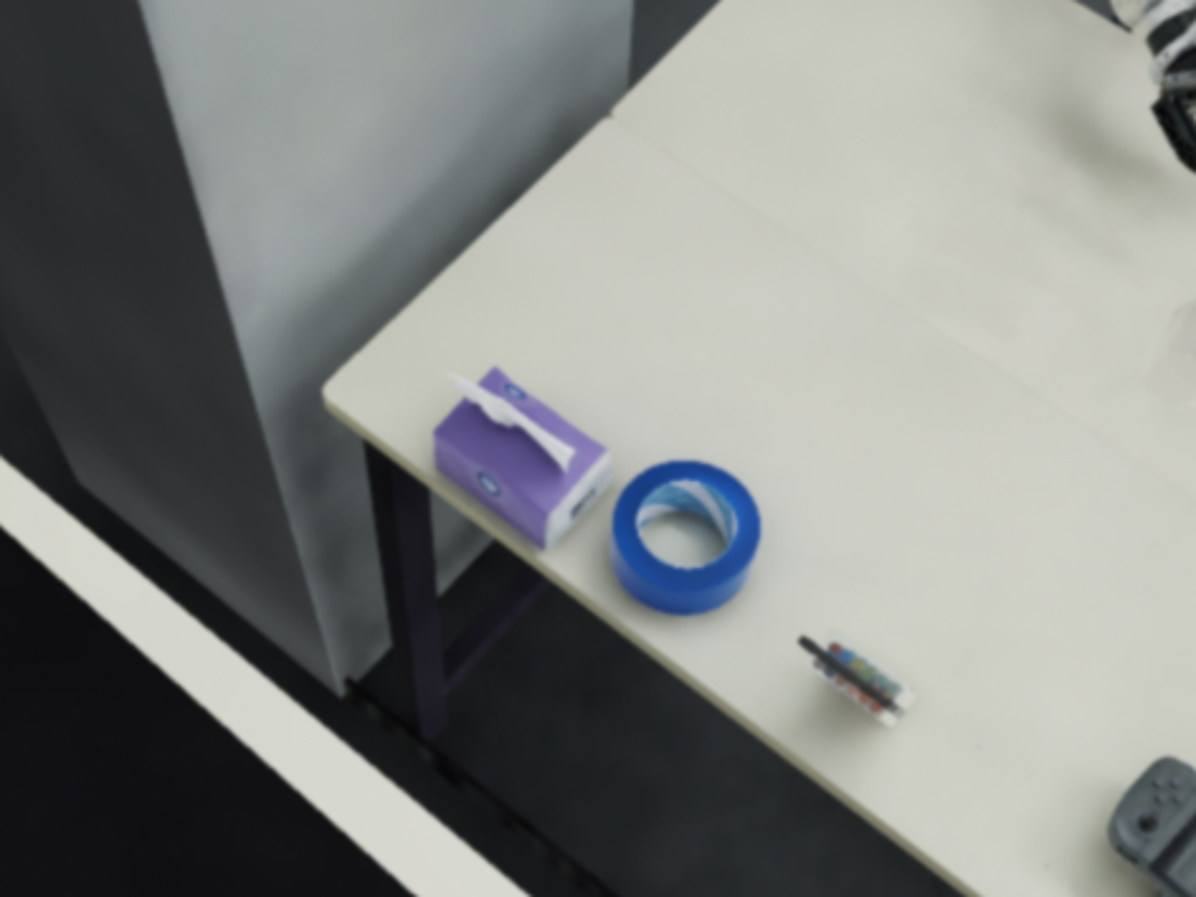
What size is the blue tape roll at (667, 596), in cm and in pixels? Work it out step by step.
Actual size ≈ 12.6 cm
Edge pixels: (685, 461), (685, 615)
Size in pixels = 615 − 461 = 154 px
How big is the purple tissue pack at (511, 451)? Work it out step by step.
Actual size ≈ 13.8 cm
Edge pixels: (453, 408), (587, 508)
Size in pixels = √((587 − 453)² + (508 − 408)²) = 167 px
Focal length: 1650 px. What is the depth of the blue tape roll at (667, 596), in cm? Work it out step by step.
Depth = focal length × actual size ÷ size in pixels = 1650 × 12.6 ÷ 154 = 135.0 cm
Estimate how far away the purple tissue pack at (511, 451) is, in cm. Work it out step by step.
Depth = focal length × actual size ÷ size in pixels = 1650 × 13.8 ÷ 167 = 136.3 cm
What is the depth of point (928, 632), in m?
1.337
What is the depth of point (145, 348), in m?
1.632
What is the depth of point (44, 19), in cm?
121.4
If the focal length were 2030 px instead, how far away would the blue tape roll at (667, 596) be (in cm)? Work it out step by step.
Depth = focal length × actual size ÷ size in pixels = 2030 × 12.6 ÷ 154 = 166.1 cm
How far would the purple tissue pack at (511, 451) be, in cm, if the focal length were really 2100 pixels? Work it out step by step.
Depth = focal length × actual size ÷ size in pixels = 2100 × 13.8 ÷ 167 = 173.5 cm
